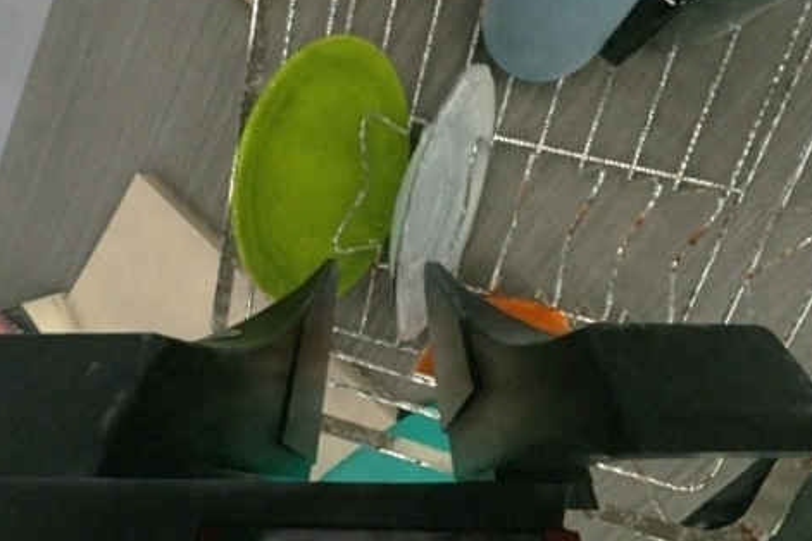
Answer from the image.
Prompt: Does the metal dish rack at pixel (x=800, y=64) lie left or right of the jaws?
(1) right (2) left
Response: (1) right

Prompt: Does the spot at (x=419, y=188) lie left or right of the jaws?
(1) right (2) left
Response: (1) right

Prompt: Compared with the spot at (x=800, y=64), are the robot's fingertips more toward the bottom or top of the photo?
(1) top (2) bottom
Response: (2) bottom

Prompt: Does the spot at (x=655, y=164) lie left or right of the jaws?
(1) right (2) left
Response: (1) right

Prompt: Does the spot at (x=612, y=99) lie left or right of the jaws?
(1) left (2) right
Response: (2) right

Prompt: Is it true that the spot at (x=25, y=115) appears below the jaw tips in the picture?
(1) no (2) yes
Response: (1) no

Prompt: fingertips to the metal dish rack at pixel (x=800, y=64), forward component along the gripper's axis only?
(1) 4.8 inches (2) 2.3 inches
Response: (1) 4.8 inches

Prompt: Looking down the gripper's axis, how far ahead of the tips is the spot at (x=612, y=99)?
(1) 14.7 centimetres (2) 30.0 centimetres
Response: (1) 14.7 centimetres

